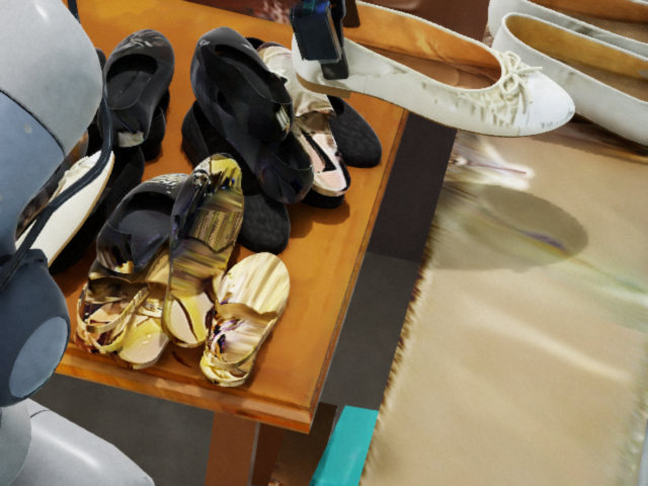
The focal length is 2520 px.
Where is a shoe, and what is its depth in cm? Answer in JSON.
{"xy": [204, 227], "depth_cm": 289.2}
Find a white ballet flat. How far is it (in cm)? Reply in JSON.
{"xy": [485, 91], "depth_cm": 211.4}
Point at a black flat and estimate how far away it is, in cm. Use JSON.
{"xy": [236, 67], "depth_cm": 296.5}
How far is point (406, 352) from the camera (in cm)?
203.0
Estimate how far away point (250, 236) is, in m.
2.94
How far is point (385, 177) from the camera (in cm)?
309.7
